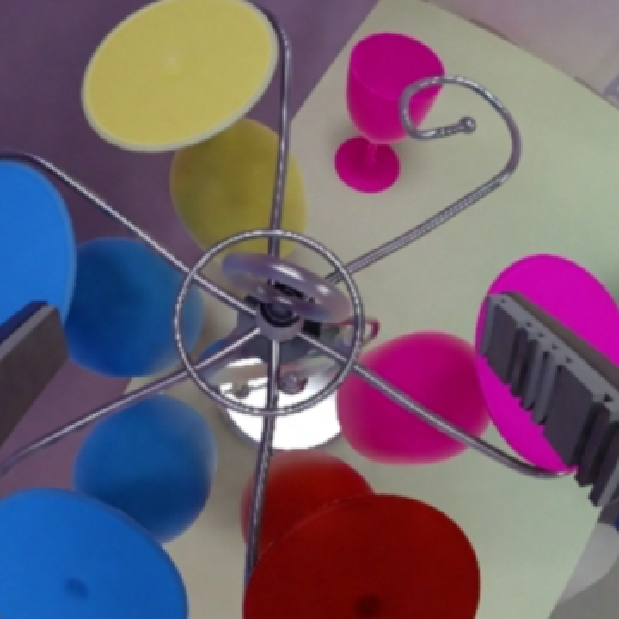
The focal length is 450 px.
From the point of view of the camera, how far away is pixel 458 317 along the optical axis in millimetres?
461

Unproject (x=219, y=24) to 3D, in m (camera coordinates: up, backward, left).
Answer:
(0.105, -0.142, 0.033)

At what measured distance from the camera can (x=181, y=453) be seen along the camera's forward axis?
0.212 m

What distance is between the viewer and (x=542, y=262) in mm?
145

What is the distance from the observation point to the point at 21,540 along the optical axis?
0.360 feet

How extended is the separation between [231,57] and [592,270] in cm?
50.9

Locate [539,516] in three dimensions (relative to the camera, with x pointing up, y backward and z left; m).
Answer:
(-0.229, -0.418, -0.251)

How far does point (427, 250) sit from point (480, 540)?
318mm

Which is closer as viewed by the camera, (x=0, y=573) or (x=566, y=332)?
(x=566, y=332)

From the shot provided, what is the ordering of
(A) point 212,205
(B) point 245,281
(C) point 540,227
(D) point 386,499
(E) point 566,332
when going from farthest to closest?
(C) point 540,227
(A) point 212,205
(D) point 386,499
(B) point 245,281
(E) point 566,332

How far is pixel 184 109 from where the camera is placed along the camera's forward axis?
0.138 metres

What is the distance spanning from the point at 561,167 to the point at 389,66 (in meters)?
0.291

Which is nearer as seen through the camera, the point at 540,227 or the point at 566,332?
the point at 566,332

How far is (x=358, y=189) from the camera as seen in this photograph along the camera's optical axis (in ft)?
1.589

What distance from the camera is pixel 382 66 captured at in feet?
1.245

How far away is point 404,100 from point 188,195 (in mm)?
118

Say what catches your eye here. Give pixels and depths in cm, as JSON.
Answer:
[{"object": "blue wine glass", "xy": [76, 588], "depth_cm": 11.5}, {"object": "silver metal wine glass rack", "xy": [257, 365], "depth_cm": 25.3}, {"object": "red wine glass", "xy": [324, 578], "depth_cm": 11.8}, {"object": "pink wine glass", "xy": [386, 78], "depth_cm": 39.4}, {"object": "yellow wine glass", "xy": [198, 95], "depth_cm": 13.9}]

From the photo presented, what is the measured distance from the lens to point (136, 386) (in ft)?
1.411
